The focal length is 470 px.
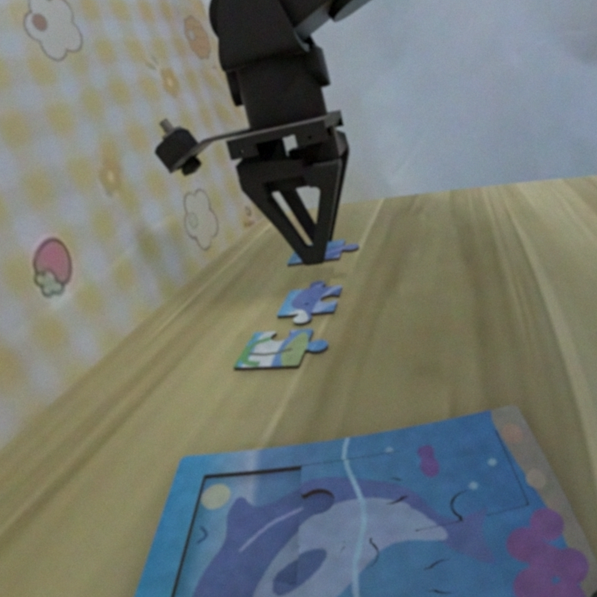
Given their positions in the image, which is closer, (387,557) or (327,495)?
(387,557)

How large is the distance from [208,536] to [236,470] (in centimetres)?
3.3

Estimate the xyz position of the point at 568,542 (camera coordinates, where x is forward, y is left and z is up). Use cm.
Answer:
(11.6, -8.5, -7.6)

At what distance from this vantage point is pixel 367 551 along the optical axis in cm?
13.5

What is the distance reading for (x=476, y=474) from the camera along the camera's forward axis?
153 mm

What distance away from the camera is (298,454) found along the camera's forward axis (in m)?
0.185

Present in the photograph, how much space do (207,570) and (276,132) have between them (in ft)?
0.770

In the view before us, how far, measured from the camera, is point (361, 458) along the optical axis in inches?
6.91

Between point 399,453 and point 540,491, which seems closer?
point 540,491

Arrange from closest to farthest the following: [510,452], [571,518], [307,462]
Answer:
[571,518], [510,452], [307,462]

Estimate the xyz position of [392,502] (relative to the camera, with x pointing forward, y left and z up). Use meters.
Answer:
(0.152, -0.033, -0.071)

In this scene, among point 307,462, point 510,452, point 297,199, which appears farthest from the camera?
point 297,199

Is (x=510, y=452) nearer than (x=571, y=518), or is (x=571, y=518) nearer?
(x=571, y=518)

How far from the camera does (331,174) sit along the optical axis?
0.939 feet

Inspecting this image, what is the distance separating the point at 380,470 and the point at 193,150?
0.848 ft

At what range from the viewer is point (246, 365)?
0.264 m

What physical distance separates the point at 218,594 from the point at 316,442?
7.7 centimetres

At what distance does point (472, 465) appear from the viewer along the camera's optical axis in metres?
0.158

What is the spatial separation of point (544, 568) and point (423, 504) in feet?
0.159

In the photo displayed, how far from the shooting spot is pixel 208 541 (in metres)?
0.153

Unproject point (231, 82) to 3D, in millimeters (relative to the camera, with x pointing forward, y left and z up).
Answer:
(296, 45, 148)

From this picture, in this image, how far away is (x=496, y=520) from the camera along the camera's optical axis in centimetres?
13.3
